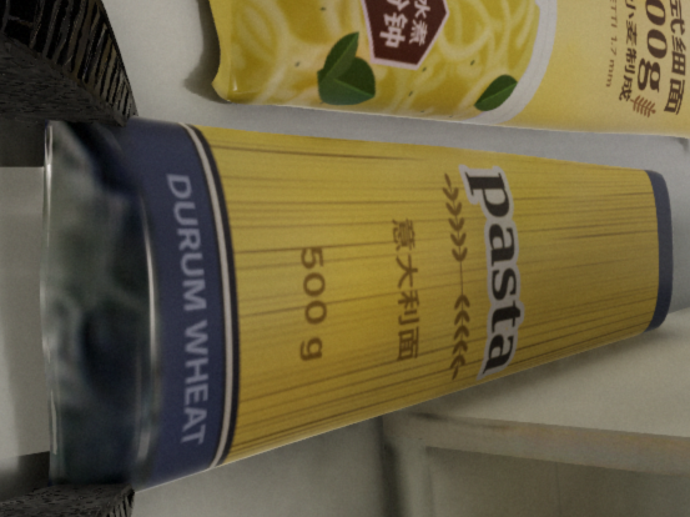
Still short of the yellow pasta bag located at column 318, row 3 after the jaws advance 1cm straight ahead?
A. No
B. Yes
B

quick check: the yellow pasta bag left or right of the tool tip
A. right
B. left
A

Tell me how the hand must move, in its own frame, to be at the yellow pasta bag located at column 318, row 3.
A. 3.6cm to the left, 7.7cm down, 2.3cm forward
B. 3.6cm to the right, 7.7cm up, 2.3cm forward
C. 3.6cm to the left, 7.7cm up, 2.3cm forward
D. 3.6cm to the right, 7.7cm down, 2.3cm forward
B

